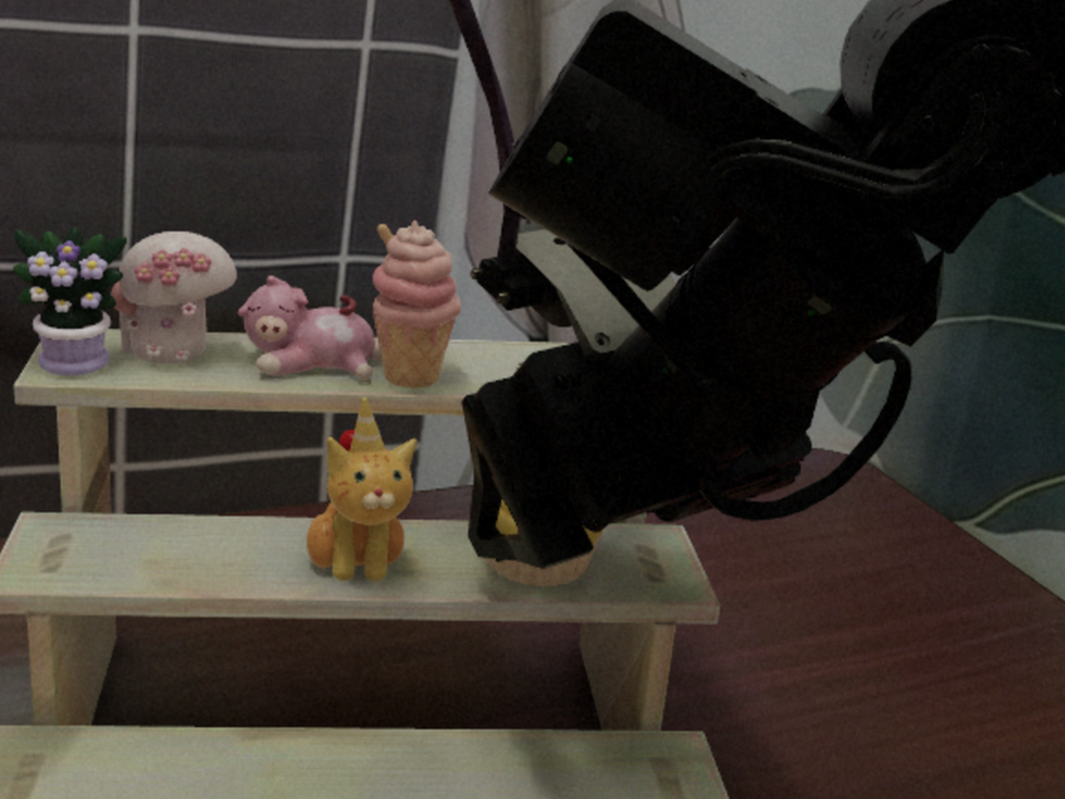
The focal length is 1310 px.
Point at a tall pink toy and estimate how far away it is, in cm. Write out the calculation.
Location: (414, 259)
Edges: (416, 220), (416, 387)
Size in the image = 387 - 220 = 167 px
Real size ~ 7.2 cm
Distance from the camera = focal length * real size / size in the image = 1310 * 7.2 / 167 = 56.5 cm
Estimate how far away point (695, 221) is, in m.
0.38
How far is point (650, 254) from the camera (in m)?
0.39
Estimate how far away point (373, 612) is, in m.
0.52
